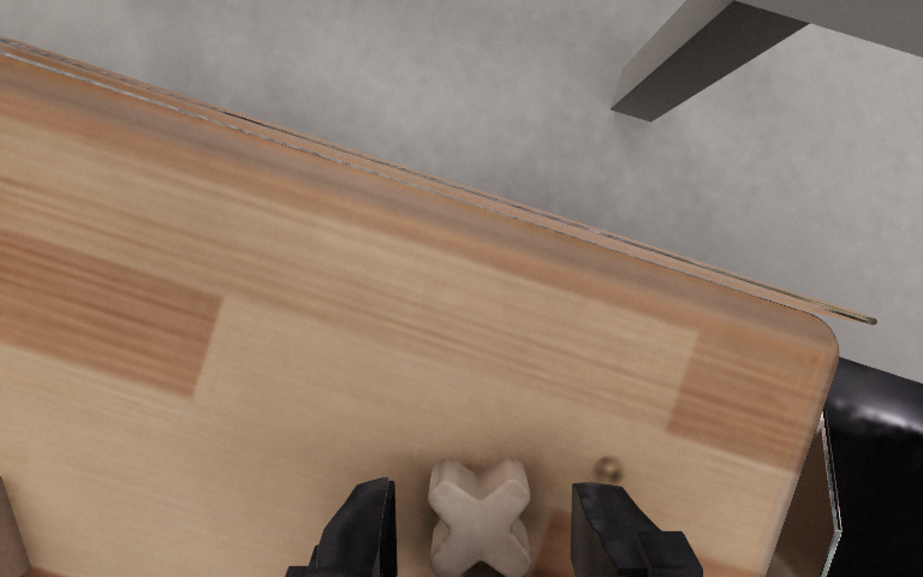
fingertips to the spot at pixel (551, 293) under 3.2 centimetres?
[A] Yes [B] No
[B]
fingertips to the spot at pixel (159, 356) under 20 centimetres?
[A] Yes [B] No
[A]
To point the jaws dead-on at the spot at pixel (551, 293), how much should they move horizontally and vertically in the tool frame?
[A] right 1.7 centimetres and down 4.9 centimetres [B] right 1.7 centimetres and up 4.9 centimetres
[B]
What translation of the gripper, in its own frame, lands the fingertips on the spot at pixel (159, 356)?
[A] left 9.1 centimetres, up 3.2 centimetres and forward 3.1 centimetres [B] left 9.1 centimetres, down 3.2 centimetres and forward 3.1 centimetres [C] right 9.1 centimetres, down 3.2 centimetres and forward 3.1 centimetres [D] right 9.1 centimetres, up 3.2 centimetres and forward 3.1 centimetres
[A]
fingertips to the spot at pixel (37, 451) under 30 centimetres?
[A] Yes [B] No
[A]
